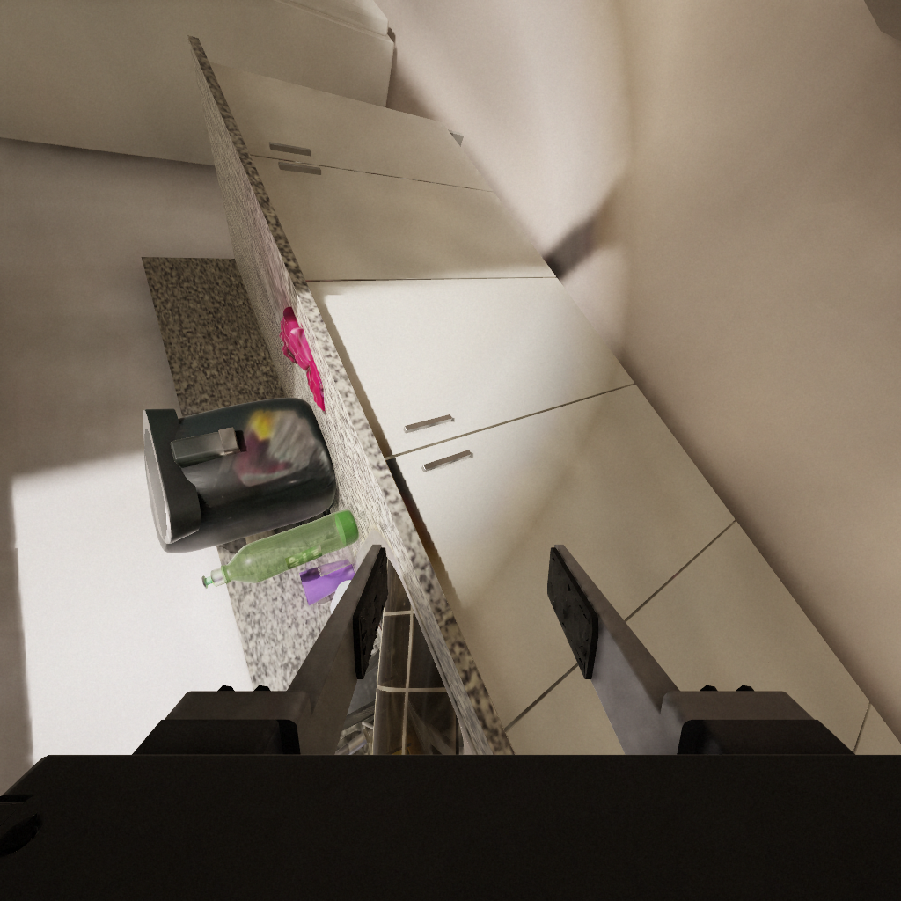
jaw tips to the surface at x=456, y=630 forward along the tool axis (inches): 9.9
Vertical direction from the tool axis to the surface at x=449, y=664 in wrist view: down
lens-to-surface at x=363, y=457 distance (inches): 20.8
